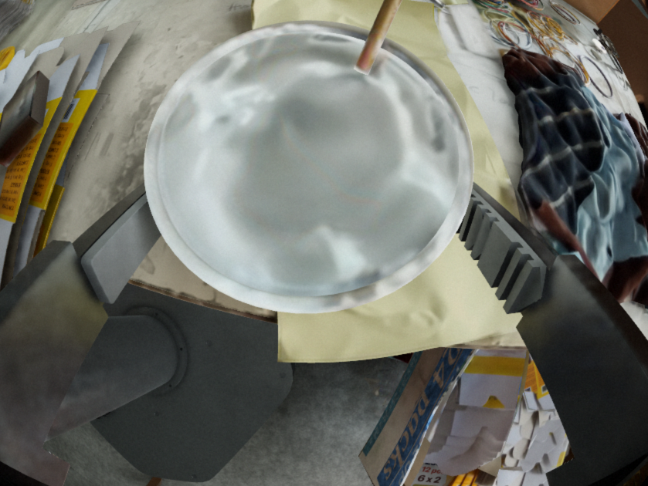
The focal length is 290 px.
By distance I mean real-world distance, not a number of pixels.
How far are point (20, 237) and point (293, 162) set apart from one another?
156mm

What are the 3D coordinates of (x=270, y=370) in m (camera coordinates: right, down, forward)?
(-0.102, 0.252, 0.523)

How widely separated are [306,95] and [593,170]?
17.5 centimetres

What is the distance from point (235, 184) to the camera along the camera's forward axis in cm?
5.4

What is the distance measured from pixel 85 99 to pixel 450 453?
0.600 m

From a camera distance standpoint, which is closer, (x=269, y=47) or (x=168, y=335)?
(x=269, y=47)

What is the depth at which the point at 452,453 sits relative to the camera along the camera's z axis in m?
0.355

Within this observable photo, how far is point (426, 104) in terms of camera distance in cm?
5.9

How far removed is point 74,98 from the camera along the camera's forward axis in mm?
107

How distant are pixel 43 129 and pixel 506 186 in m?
0.237

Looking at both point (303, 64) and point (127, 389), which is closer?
point (303, 64)

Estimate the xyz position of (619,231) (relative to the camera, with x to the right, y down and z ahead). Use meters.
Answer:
(0.180, -0.004, 0.110)

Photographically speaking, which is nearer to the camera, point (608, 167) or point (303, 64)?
point (303, 64)

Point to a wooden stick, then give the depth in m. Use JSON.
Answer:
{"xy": [378, 32], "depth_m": 0.051}

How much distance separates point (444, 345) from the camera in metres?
0.102

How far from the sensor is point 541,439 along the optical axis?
332 millimetres

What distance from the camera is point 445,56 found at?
13.0cm

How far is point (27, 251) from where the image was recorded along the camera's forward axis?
9.0 centimetres
